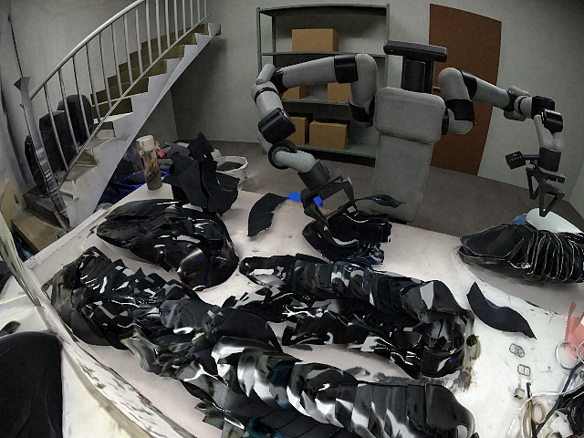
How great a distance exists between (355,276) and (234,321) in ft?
0.763

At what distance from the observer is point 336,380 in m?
0.301

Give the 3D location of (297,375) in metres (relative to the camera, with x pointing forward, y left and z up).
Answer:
(0.300, -0.008, -0.206)

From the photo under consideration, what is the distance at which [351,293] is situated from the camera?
456 mm

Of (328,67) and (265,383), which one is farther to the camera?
(328,67)

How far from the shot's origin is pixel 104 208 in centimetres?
83.4

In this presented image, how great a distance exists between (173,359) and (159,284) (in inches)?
7.37

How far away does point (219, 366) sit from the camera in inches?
12.73

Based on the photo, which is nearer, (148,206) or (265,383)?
(265,383)

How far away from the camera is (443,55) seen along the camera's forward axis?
0.499 metres

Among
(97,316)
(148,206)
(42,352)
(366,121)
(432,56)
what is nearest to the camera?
(42,352)

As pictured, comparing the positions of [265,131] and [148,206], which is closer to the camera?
[265,131]

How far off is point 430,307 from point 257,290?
0.328 meters

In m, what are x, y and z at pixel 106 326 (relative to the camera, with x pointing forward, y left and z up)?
(0.361, 0.337, -0.195)

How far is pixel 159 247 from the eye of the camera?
569 mm

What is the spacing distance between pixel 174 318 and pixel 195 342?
0.055m

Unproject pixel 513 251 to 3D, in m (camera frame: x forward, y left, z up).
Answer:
(0.462, -0.529, -0.077)

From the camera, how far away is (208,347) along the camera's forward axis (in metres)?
0.377

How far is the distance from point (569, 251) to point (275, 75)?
0.943 meters

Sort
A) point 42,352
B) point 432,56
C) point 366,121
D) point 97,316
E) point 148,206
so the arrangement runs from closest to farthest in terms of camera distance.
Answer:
point 42,352
point 97,316
point 432,56
point 148,206
point 366,121

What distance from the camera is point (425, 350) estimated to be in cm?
34.7

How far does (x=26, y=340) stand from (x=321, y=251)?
25.87 inches

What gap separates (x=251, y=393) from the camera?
0.959 feet
